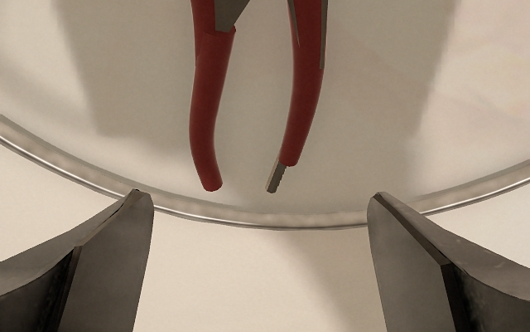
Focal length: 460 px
do i go right to grab the red handled slip joint pliers at (207, 45)?
[A] Yes
[B] No
B
If the gripper moves 0.09 m in the direction it points, is it still short of the red handled slip joint pliers at (207, 45), or not?
[A] Yes
[B] No
B
distance left right from fingers to the surface at (498, 187)?
[A] 0.113 m to the right
[B] 0.113 m to the left
A
How far to go forward till I'm level with the surface at (498, 187)?
[A] 0.020 m
[B] 0.042 m
B
Determine which is closer to the fingertips between the surface at (257, 224) and the surface at (214, 38).
[A] the surface at (214, 38)
[B] the surface at (257, 224)
A
